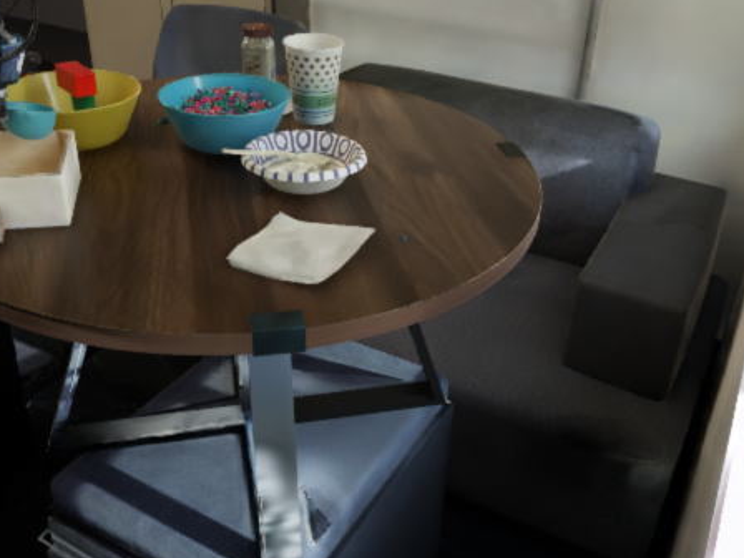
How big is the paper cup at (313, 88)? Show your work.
Physical span ~ 13.6 cm
Edges: (313, 33), (313, 124)
Apparent span = 124 - 33 = 91 px
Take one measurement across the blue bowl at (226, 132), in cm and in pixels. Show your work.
Physical span ~ 14.7 cm
Edges: (166, 113), (281, 113)
Apparent span = 281 - 166 = 115 px
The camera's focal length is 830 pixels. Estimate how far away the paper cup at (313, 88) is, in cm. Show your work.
Depth = focal length * physical span / apparent span = 830 * 13.6 / 91 = 124.0 cm
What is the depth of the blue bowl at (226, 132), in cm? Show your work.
Depth = focal length * physical span / apparent span = 830 * 14.7 / 115 = 106.1 cm
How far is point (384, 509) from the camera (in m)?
1.276
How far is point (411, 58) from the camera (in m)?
2.681
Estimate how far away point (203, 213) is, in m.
0.949
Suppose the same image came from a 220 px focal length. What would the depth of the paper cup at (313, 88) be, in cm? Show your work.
Depth = focal length * physical span / apparent span = 220 * 13.6 / 91 = 32.9 cm
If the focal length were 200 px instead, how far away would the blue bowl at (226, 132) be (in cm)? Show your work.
Depth = focal length * physical span / apparent span = 200 * 14.7 / 115 = 25.6 cm
